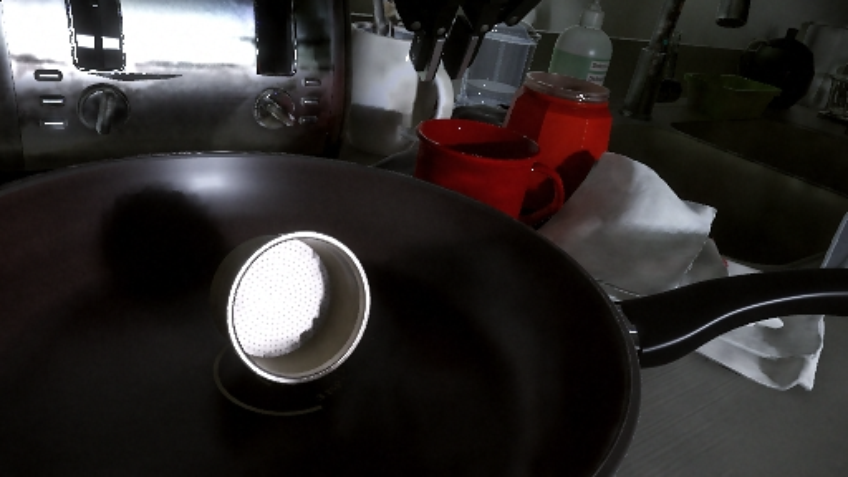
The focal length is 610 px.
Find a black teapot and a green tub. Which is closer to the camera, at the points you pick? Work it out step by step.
Black teapot: at (789, 72), depth ≈ 126.8 cm
Green tub: at (719, 93), depth ≈ 107.0 cm
Depths: 107.0 < 126.8
Closer: green tub
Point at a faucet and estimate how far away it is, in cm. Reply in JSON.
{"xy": [653, 70], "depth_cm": 94.6}
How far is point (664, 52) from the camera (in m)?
0.942
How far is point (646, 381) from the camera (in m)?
0.343
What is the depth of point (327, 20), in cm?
48.3
